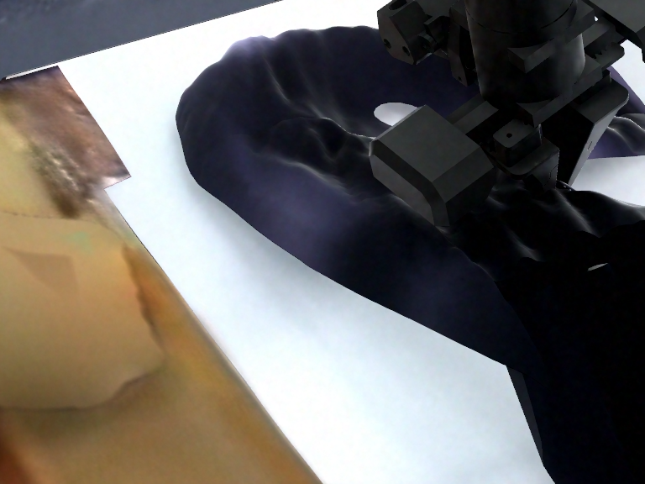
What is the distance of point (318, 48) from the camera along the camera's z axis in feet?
5.349

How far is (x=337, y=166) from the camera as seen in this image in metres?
1.513

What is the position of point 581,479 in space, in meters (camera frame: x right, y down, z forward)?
(0.135, 0.124, 1.366)

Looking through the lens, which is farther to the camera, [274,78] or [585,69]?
[274,78]

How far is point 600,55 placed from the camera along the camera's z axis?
4.572ft

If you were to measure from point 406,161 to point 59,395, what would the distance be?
23.4 cm

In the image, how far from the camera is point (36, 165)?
1.575 metres

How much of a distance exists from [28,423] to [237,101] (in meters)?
0.266

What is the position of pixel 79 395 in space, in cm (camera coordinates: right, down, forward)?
(-13.2, 8.3, 142.2)

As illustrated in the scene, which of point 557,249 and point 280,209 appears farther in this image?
point 280,209

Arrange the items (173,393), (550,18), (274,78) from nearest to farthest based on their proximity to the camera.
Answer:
1. (550,18)
2. (173,393)
3. (274,78)

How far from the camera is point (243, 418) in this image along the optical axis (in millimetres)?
1421

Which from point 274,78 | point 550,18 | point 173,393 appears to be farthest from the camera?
point 274,78

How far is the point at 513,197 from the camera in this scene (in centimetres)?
143.5

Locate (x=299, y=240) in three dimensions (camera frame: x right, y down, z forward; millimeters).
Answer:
(-13, -1, 1471)

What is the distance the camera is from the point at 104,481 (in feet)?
4.502

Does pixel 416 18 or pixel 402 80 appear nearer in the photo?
pixel 416 18

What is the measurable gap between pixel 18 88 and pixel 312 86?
0.186m

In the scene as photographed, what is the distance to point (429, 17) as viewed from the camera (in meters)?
1.383

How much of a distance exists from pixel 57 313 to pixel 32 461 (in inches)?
4.72

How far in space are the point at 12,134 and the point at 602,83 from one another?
0.392 metres

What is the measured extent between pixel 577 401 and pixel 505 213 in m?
0.122

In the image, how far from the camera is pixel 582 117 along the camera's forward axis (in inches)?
54.91
